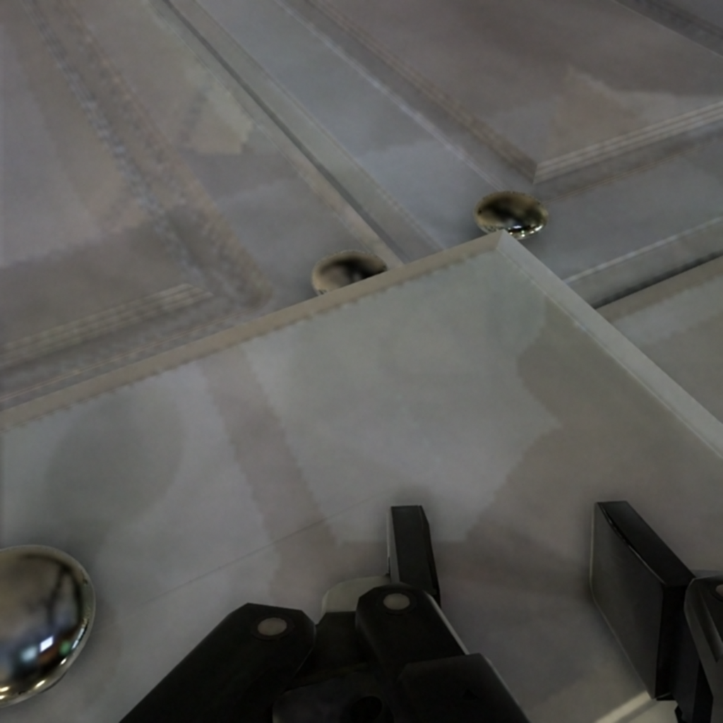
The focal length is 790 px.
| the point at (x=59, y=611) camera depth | 142 mm |
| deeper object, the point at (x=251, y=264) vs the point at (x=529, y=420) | the point at (x=251, y=264) |
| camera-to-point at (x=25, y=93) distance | 450 mm |
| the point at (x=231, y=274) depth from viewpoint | 341 mm |
